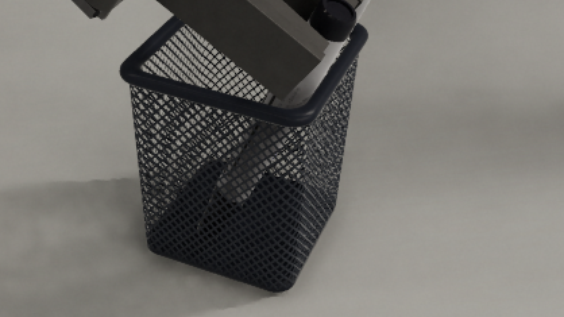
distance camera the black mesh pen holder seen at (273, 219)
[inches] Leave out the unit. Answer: 13.0
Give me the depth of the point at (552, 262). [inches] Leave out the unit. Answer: 15.0
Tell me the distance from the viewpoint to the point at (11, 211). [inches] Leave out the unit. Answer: 15.4
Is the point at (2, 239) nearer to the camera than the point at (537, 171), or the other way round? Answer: point at (2, 239)
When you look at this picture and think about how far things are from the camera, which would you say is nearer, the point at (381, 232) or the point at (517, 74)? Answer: point at (381, 232)
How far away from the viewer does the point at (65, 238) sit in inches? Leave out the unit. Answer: 14.9
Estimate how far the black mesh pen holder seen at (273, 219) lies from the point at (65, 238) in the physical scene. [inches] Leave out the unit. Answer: 4.2
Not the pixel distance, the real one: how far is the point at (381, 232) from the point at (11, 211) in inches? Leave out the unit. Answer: 6.7
